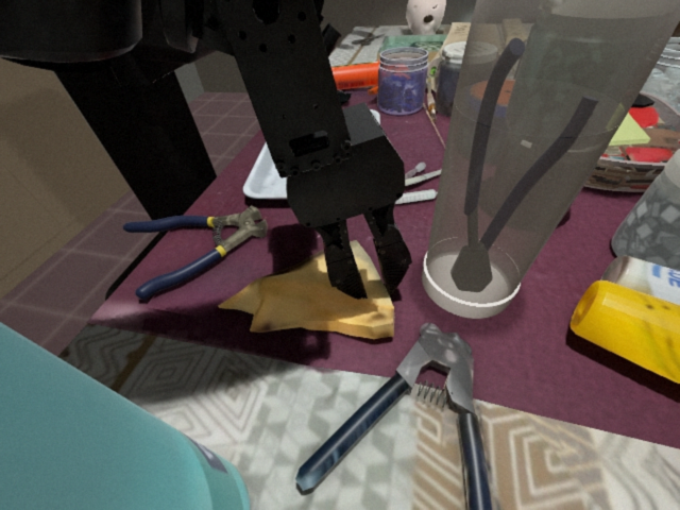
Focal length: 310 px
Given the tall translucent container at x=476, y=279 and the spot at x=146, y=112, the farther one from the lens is the spot at x=146, y=112.
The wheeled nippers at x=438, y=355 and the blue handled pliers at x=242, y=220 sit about 12.0 inches from each other.
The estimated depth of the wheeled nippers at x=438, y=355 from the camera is 10.9 inches.
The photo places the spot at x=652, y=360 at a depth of 9.7 inches.
